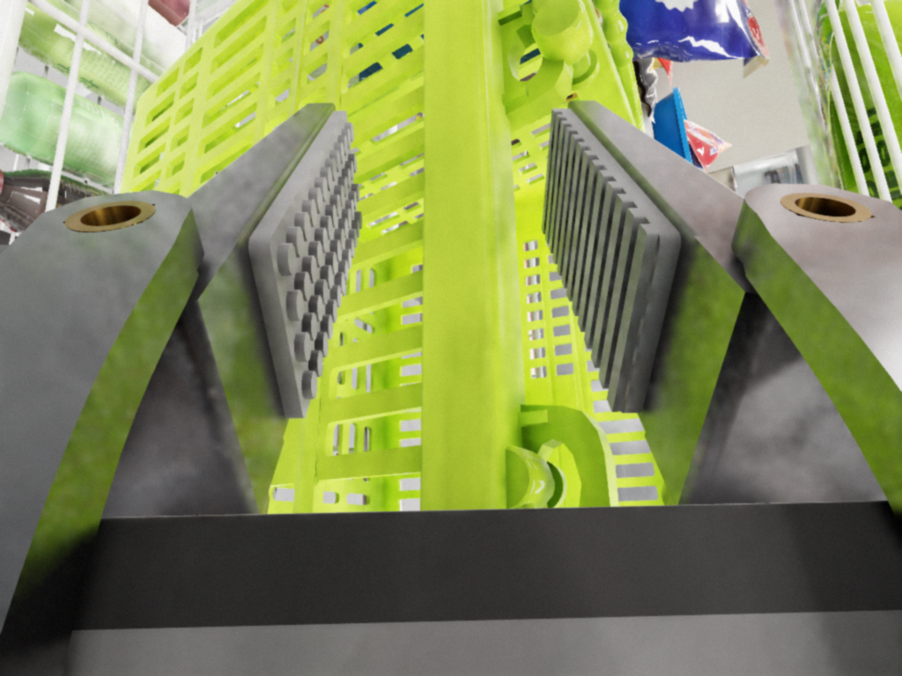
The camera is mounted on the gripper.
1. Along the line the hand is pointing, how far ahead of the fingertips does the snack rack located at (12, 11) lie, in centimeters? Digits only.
14.3
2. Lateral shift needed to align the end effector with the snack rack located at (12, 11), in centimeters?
15.7 to the left
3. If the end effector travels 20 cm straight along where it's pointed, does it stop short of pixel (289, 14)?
No.
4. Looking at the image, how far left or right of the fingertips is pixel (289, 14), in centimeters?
4.9 to the left
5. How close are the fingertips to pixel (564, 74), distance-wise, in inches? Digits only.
1.3
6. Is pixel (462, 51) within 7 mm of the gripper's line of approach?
No.
